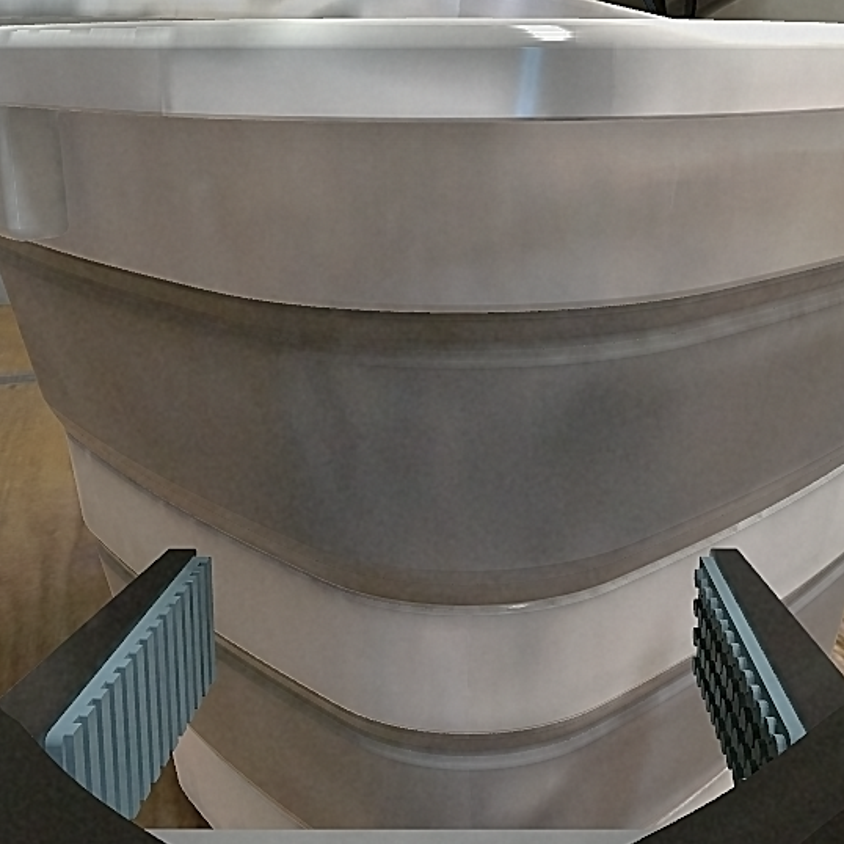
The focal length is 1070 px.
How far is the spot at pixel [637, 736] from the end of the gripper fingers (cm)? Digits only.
4.9
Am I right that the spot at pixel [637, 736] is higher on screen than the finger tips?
no
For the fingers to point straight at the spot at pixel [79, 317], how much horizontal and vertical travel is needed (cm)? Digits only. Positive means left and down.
(7.4, -4.8)
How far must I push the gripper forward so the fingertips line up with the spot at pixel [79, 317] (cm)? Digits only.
1.8
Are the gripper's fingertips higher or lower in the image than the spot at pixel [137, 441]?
lower
